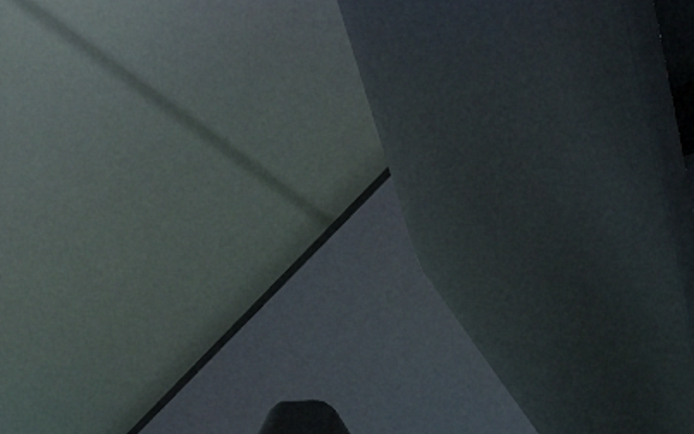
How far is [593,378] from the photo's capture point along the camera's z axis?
0.166 meters

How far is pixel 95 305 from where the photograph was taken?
114.3 cm

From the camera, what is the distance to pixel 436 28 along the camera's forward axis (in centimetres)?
16.8

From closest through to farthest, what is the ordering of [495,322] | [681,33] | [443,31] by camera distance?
1. [443,31]
2. [495,322]
3. [681,33]

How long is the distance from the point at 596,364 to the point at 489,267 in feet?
0.109

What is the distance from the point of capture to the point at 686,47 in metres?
0.260

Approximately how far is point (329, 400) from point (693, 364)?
0.832m

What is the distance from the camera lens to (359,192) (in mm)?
1141

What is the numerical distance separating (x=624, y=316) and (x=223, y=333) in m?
1.045

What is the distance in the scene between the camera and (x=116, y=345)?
1.165m

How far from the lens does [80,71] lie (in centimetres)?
104.5

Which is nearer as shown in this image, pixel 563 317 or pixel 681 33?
pixel 563 317

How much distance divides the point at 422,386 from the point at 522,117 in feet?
2.465

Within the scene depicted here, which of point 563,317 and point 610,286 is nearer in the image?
point 610,286

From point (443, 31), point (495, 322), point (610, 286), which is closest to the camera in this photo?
point (610, 286)

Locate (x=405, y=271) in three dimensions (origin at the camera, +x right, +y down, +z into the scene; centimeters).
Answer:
(3.7, 3.4, 97.2)

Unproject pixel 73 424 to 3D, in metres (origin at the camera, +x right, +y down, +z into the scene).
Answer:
(-0.214, 0.162, 1.194)

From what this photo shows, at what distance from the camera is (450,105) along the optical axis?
0.177m

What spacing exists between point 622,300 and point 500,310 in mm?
55

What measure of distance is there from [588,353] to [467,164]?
0.096 feet

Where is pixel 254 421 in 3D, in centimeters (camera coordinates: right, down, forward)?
(-6.1, 13.4, 100.8)

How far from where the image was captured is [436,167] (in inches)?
7.83
